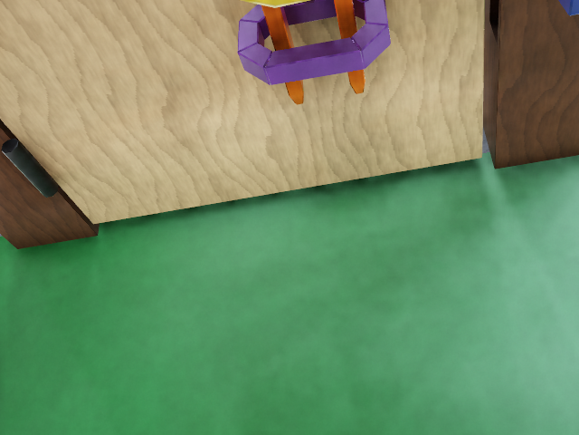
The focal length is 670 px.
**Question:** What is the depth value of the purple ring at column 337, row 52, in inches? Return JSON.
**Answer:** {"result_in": 5.8}

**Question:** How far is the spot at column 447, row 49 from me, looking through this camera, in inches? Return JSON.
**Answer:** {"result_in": 7.7}

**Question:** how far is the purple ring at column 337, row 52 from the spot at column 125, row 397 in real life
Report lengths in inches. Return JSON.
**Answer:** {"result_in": 5.7}

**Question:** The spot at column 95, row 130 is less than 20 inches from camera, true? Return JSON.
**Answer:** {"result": true}

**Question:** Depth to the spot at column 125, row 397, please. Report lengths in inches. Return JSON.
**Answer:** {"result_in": 9.0}

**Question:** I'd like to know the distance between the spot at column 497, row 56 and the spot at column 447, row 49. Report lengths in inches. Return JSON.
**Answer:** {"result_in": 0.7}

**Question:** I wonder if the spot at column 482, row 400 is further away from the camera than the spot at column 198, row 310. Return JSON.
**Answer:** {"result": false}

